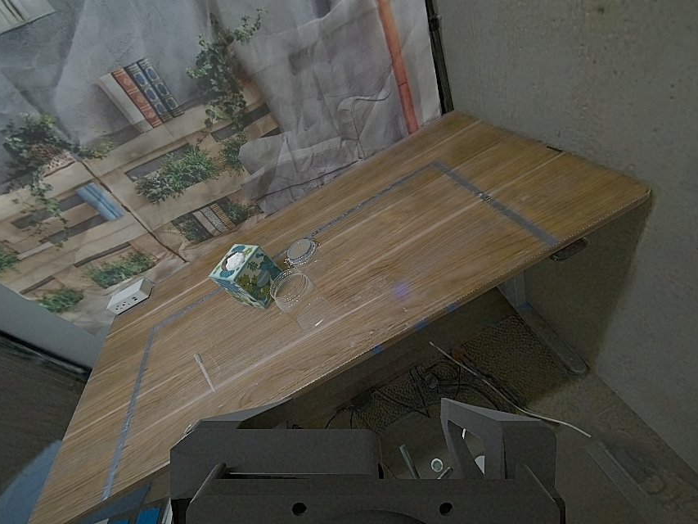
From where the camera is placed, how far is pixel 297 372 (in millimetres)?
651

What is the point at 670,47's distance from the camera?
0.446m

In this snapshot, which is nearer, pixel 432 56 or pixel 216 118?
pixel 216 118

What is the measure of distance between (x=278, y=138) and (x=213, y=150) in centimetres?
20.9

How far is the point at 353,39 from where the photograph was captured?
3.026 ft

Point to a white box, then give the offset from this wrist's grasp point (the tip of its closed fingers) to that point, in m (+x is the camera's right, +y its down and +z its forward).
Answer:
(144, 289), offset (-0.756, 0.012, 0.976)

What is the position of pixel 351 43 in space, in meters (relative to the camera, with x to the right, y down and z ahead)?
(0.011, -0.657, 0.928)

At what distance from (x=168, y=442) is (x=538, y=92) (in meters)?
1.168

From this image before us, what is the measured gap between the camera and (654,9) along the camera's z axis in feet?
1.455

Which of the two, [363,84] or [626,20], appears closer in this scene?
[626,20]

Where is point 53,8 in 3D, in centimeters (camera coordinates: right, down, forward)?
(-66.7, -57.4, 73.1)

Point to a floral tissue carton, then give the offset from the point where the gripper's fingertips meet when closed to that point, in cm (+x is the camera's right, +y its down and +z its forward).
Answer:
[245,283], offset (-26.5, -3.5, 59.0)

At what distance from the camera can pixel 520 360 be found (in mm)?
1271

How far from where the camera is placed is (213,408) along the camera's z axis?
0.687m

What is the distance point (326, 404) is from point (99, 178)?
4.219 ft

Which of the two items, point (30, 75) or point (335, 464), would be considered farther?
point (30, 75)

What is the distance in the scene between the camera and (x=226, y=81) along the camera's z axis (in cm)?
89.2

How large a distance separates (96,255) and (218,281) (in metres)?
0.596

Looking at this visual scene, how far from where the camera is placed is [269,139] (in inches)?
41.12
